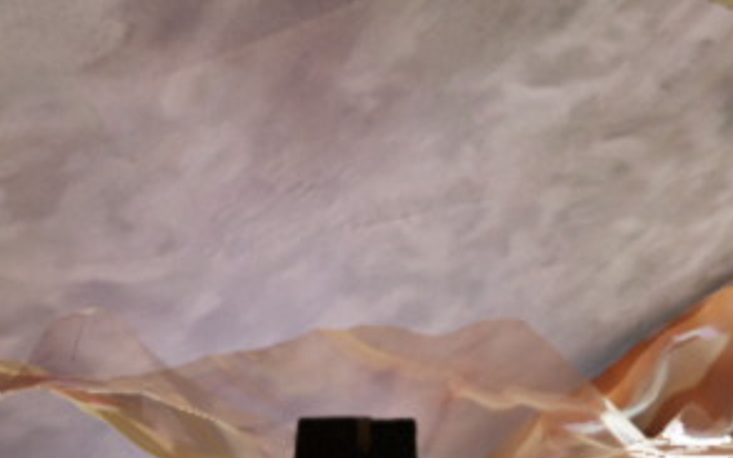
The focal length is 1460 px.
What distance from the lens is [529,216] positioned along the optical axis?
0.28 m

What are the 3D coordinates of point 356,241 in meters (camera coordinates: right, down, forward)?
(-0.002, 0.002, 0.261)

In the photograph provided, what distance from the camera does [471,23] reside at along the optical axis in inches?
9.00

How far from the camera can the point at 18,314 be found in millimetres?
232

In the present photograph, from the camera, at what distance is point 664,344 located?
1.127ft

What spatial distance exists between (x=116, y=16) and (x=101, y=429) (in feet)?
0.33

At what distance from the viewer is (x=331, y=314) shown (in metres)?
0.28

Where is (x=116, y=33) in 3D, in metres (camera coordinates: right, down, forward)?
(-0.034, -0.026, 0.195)

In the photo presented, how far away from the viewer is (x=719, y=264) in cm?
34.0

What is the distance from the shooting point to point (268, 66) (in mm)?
214

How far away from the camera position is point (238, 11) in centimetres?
20.2

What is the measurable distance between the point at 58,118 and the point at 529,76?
84mm

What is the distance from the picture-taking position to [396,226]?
0.26 meters

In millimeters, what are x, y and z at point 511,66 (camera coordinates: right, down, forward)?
(24, -27, 242)
